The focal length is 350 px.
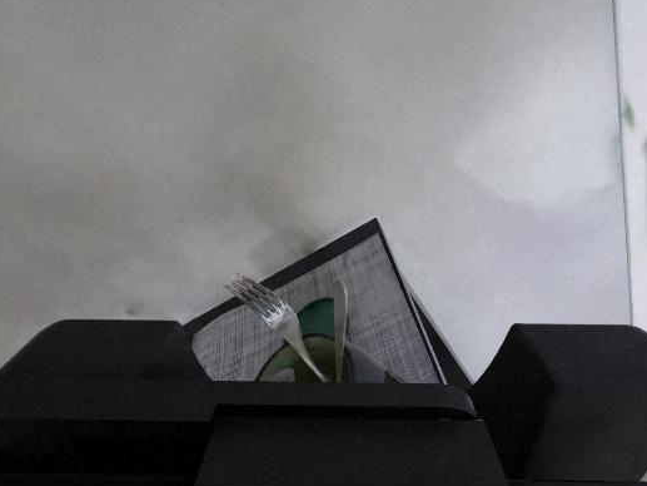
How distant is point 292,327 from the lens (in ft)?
0.85

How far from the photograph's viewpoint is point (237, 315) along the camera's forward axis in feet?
1.69

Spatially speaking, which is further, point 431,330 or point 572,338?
point 431,330

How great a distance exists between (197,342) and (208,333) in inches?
0.94

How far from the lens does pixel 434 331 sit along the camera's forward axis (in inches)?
22.66

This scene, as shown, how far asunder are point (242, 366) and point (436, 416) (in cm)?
44.3

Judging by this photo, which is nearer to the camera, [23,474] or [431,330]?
[23,474]

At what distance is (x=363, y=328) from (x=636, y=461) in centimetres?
33.3

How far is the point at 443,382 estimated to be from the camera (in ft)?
0.96

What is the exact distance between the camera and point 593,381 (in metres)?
0.04

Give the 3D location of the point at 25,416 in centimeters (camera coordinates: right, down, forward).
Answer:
(-3.1, 1.8, 3.7)

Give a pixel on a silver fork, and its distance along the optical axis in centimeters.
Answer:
[283,326], 26.2 centimeters

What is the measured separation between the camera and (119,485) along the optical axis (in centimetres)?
3.8

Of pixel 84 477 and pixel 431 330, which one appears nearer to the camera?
pixel 84 477

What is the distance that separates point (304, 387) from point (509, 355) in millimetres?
32

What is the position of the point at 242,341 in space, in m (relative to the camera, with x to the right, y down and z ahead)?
(-0.110, 0.136, 0.475)

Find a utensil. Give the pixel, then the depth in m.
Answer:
[339,316], 0.217 m

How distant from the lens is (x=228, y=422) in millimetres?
37

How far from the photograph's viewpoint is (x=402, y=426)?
36mm
